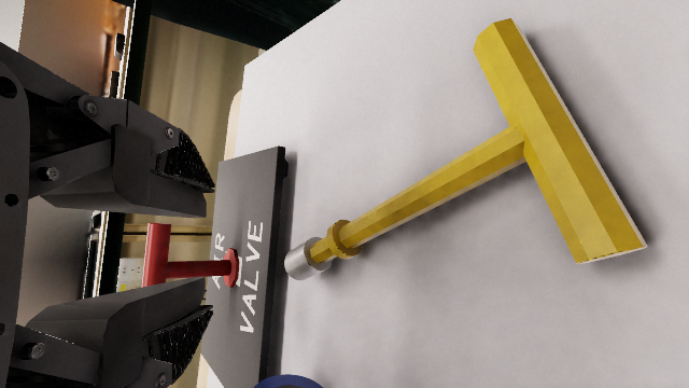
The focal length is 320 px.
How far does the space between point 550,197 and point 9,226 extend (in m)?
0.123

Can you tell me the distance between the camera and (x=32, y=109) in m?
0.093

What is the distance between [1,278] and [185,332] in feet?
0.322

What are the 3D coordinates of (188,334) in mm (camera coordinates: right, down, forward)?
(-72, 65, 150)

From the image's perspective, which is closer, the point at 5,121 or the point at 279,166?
the point at 5,121

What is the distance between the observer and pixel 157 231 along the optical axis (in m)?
0.229

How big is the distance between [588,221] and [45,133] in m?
0.152

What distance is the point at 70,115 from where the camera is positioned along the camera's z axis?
0.097 metres

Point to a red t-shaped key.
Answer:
(177, 268)

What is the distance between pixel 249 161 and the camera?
0.853 ft

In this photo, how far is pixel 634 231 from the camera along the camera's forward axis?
0.075 m

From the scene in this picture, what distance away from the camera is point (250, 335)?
0.228 meters

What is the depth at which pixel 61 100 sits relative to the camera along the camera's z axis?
9.5cm

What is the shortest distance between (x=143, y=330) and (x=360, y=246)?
9.5cm

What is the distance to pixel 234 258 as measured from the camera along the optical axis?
258mm

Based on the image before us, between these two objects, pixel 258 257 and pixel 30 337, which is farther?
pixel 258 257

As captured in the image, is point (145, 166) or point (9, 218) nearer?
point (9, 218)

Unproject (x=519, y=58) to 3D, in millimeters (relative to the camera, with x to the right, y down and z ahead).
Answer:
(52, -40, 97)
